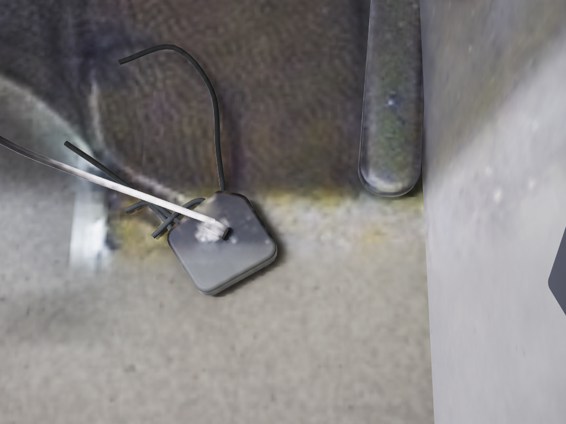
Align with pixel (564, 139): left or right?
right
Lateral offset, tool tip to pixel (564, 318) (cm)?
17.2cm right
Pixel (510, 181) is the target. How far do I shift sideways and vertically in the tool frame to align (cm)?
17.2cm right, 18.1cm down
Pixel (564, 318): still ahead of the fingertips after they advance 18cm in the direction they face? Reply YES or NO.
YES
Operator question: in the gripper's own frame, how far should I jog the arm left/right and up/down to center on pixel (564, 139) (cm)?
17.4cm right, 11.8cm down
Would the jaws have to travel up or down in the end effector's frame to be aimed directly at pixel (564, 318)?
down
